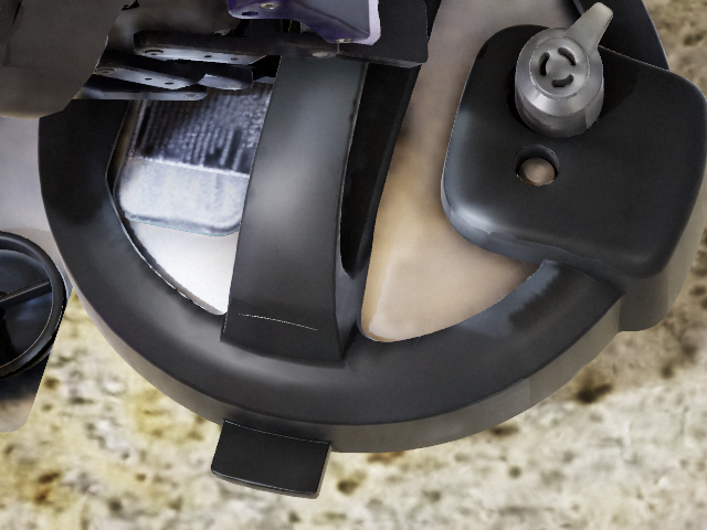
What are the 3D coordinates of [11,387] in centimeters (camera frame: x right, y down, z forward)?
(-16.8, 6.0, 105.8)

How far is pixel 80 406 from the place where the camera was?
888 millimetres

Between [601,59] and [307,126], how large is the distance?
0.367 ft

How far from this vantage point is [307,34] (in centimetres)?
66.2

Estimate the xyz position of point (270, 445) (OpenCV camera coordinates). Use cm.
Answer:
(-2.8, 6.1, 73.4)

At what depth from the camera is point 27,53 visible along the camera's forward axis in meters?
0.60

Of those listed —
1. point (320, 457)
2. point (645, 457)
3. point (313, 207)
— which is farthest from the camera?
point (645, 457)

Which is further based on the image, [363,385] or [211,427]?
[211,427]

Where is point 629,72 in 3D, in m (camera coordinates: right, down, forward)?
(0.093, -0.065, 0.730)

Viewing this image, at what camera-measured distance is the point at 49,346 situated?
1051 mm

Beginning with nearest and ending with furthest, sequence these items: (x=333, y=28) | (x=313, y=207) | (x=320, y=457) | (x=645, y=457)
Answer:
(x=333, y=28) < (x=313, y=207) < (x=320, y=457) < (x=645, y=457)

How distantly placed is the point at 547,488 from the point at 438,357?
0.543ft

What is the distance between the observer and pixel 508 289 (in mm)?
721

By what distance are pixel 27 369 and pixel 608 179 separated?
42.1cm

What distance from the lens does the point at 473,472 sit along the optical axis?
0.86 meters

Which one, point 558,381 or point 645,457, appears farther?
point 645,457

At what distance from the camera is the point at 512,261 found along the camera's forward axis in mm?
723

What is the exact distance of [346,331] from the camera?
0.71m

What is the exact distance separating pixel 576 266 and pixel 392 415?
78 millimetres

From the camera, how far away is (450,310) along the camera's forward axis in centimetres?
71.9

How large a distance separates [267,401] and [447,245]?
79 millimetres

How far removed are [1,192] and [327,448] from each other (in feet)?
1.39
